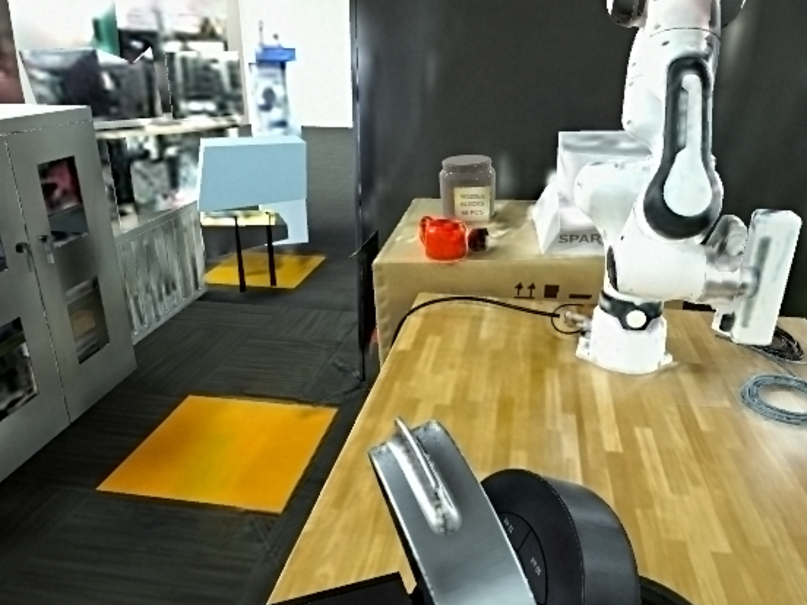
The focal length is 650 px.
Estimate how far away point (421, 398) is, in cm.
114.1
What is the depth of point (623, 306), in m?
1.205
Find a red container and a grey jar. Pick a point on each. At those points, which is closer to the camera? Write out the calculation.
Red container: at (439, 240), depth ≈ 161.1 cm
Grey jar: at (470, 192), depth ≈ 187.7 cm
Comparison: 161.1 < 187.7
Closer: red container
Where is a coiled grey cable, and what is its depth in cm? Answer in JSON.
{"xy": [778, 412], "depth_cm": 108.8}
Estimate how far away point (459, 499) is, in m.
0.240
